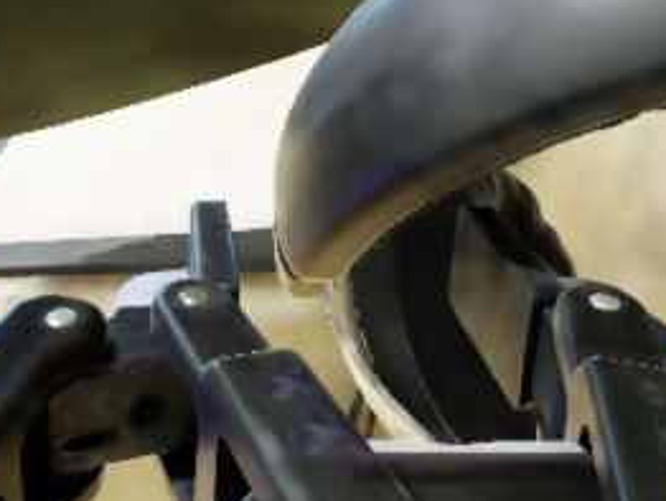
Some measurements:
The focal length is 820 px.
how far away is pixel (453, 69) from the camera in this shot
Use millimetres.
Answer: It's 136 millimetres away.
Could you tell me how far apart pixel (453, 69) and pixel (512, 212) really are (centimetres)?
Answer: It's about 14.7 centimetres.
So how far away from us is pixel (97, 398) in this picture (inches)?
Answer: Roughly 4.4 inches from the viewpoint.
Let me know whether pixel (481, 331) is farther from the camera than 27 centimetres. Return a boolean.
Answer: false
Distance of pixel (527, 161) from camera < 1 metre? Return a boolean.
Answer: true
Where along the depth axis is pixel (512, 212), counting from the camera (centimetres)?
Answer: 27.8 centimetres or so.
